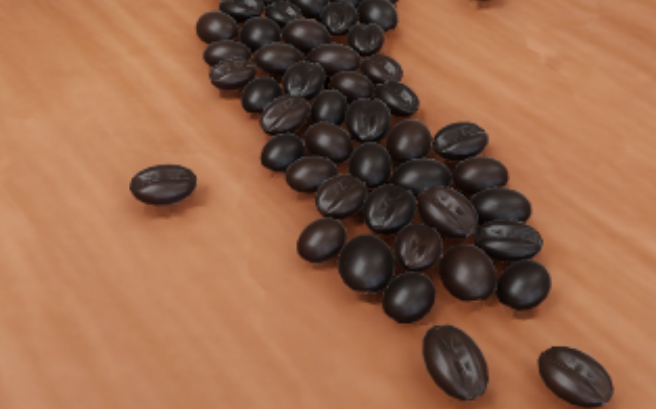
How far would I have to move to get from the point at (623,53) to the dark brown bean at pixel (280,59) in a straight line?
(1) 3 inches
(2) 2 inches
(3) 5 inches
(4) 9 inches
1
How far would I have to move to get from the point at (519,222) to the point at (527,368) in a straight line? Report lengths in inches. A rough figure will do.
1 inch.
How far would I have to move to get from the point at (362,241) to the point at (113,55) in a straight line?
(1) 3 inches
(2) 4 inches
1
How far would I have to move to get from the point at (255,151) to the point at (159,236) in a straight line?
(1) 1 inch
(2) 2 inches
1
